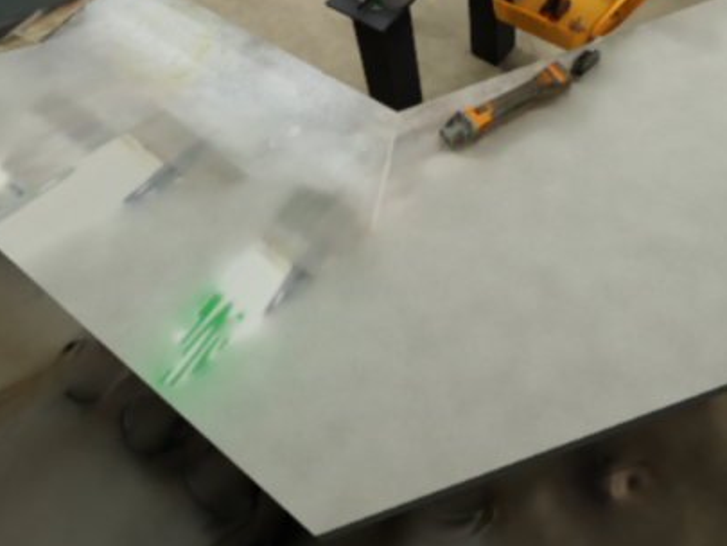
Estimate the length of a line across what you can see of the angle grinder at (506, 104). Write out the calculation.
Actual span ≈ 35.1 cm
Opposite edges: (441, 138), (569, 72)
Span in the image = √((569 - 441)² + (138 - 72)²) = 144 px
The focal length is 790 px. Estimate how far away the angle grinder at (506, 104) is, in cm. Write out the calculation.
Distance = focal length × actual span / span in the image = 790 × 35.1 / 144 = 192.6 cm
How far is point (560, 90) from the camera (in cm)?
195.6
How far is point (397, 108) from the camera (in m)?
2.852
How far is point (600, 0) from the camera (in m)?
2.434
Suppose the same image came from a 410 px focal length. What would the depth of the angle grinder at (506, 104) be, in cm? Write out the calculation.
Distance = focal length × actual span / span in the image = 410 × 35.1 / 144 = 99.9 cm
